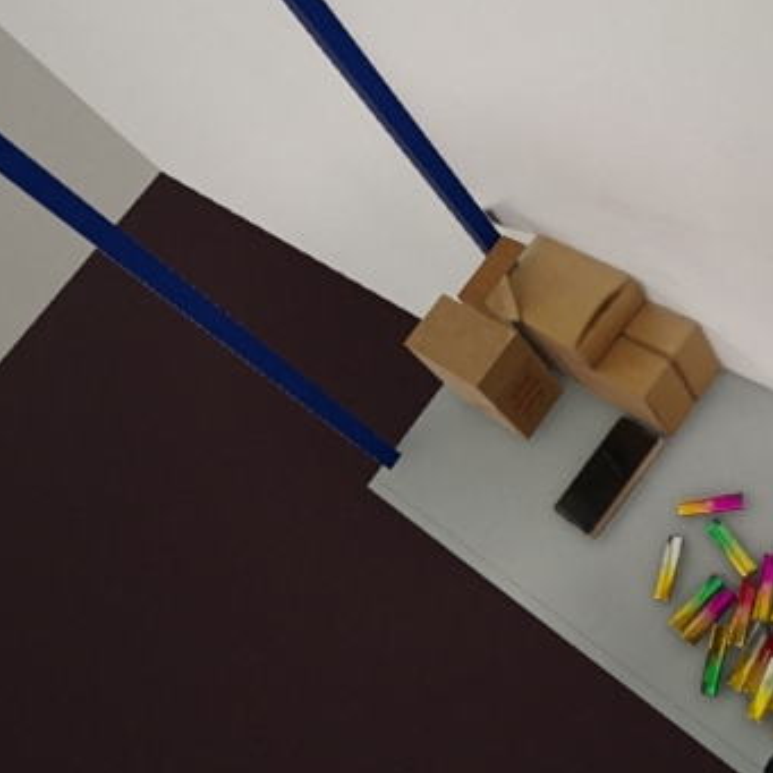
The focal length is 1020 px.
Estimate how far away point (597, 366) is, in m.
1.301
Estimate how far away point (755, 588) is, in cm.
119.2
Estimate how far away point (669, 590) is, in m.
1.236
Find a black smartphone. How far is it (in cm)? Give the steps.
Pixel: (597, 495)
Opposite edges: (574, 525), (645, 428)
Apparent size = √((645 - 574)² + (525 - 428)²) = 120 px
Physical size ≈ 16.0 cm
Distance = focal length × physical size / apparent size = 1020 × 16.0 / 120 = 136.0 cm
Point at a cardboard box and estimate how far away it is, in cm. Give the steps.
Pixel: (576, 289)
Opposite edges: (510, 269), (625, 329)
Apparent size = √((625 - 510)² + (329 - 269)²) = 130 px
Physical size ≈ 18.0 cm
Distance = focal length × physical size / apparent size = 1020 × 18.0 / 130 = 141.2 cm
